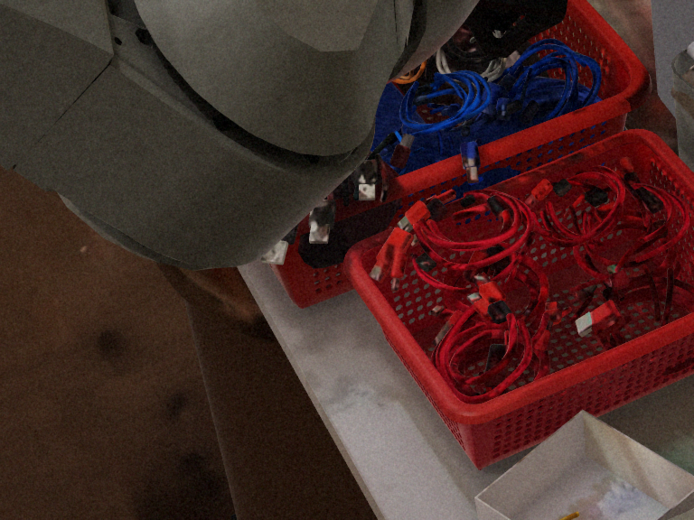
1. Depth reading at the red cable coil at pixel (496, 378)? Use m. Digits only.
1.26
2. Find the depth of the point at (534, 280). Use m. Digits only.
1.40
3. Where along the depth axis is the blue cable coil at pixel (463, 116), counting from the camera? Use m. Digits only.
1.36
